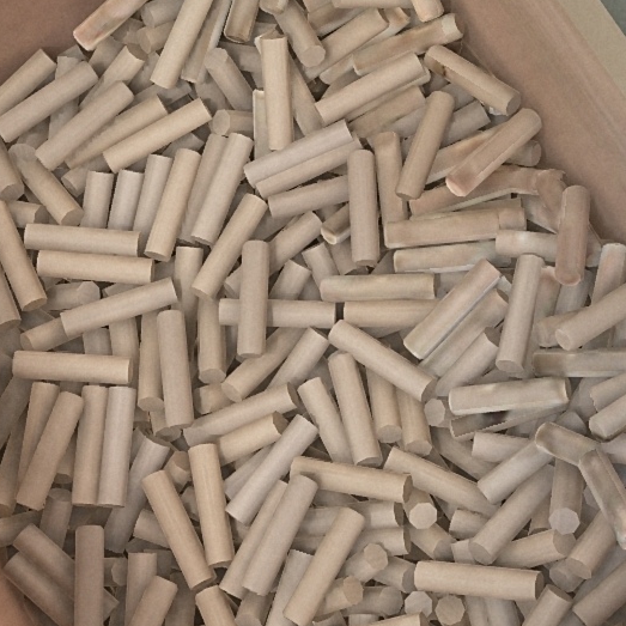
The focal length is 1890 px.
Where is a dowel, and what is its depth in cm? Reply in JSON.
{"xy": [177, 368], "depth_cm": 64.7}
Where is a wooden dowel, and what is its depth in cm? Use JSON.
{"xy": [298, 20], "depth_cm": 68.2}
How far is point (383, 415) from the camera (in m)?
0.639
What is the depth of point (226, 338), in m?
0.671
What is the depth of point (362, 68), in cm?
68.5
